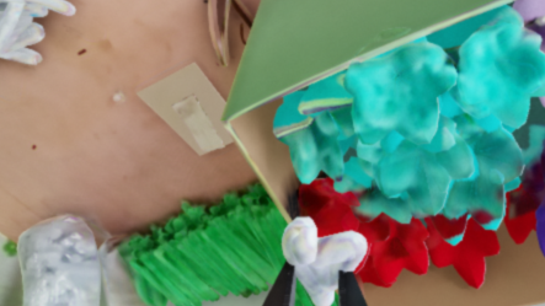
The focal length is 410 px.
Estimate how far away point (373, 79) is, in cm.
12.8
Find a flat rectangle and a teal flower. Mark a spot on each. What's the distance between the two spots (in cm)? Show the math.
Flat rectangle: pixel (172, 87), depth ≈ 30.0 cm
Teal flower: pixel (395, 84), depth ≈ 13.4 cm
Difference in the image plane ≈ 13.7 cm
Depth difference = 30.0 - 13.4 = 16.6 cm
Distance = √(difference in the image plane² + depth difference²) = √(13.7² + 16.6²) = 21.5 cm
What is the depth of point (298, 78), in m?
0.131
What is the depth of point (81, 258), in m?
0.357
